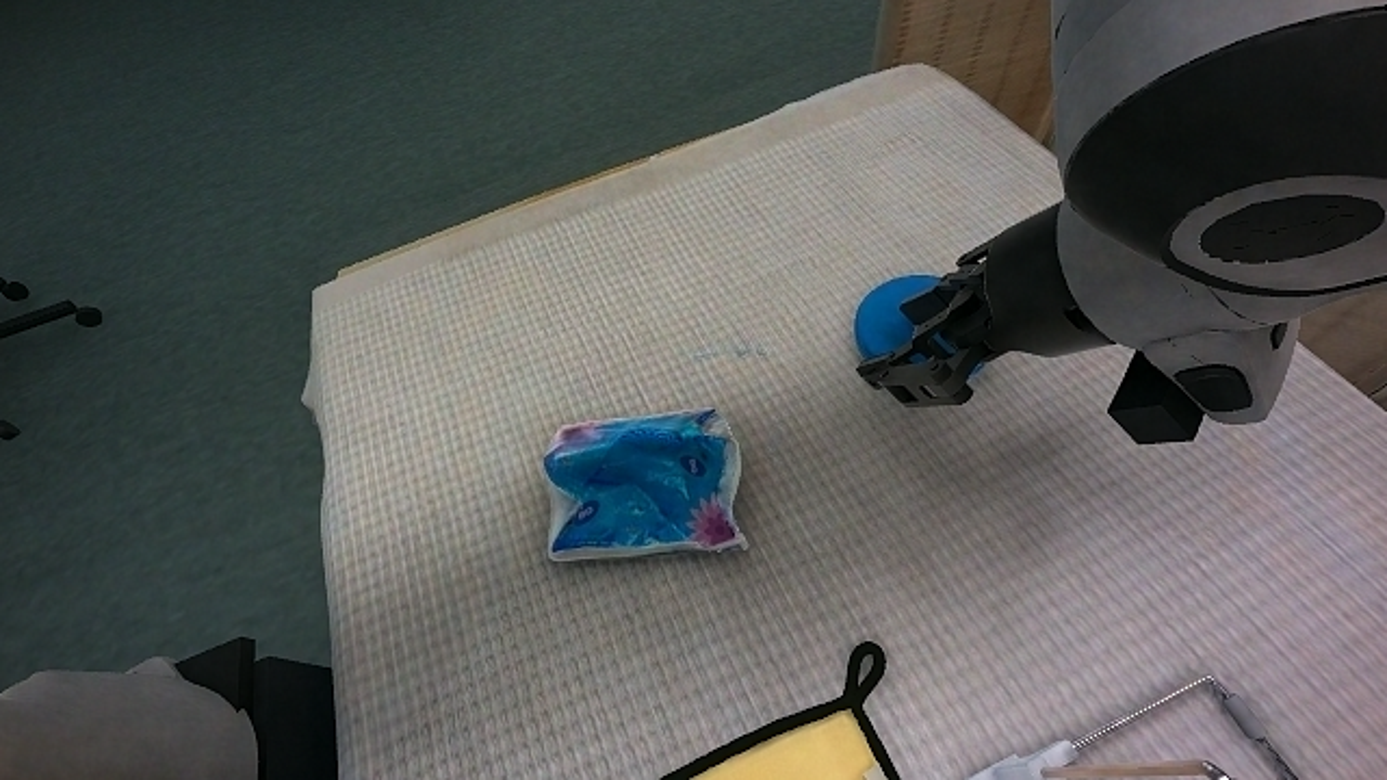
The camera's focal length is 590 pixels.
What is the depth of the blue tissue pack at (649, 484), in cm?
42.0
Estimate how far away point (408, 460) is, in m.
0.473
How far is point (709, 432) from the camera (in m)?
0.390
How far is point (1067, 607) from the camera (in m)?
0.357
